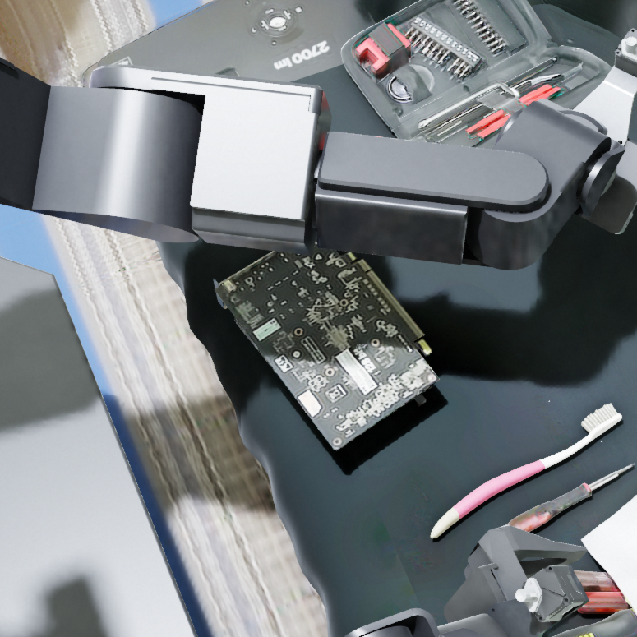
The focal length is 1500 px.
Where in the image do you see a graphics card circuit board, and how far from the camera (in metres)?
(284, 294), 1.171 metres

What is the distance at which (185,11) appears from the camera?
1.715 m

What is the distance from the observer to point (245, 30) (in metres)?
1.568

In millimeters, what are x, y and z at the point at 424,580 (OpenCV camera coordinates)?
(77, 190, 1088)

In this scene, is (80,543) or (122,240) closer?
(80,543)

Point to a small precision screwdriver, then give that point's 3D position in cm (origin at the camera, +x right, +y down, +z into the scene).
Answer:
[552, 510], at (17.2, 14.0, 109.7)

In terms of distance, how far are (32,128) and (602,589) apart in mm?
510

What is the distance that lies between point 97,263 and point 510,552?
0.715 meters

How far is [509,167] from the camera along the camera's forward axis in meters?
0.983

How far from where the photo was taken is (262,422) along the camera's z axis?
119.6 cm

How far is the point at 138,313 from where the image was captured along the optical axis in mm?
1518

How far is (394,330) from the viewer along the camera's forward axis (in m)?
1.150

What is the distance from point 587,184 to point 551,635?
1.051 ft

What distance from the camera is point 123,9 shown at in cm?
172.1

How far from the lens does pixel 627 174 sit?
1098mm

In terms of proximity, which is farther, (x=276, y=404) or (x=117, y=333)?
(x=117, y=333)

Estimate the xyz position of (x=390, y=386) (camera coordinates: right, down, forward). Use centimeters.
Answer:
(5.4, 5.1, 112.6)

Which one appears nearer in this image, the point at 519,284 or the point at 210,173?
the point at 210,173

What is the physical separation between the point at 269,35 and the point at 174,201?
602mm
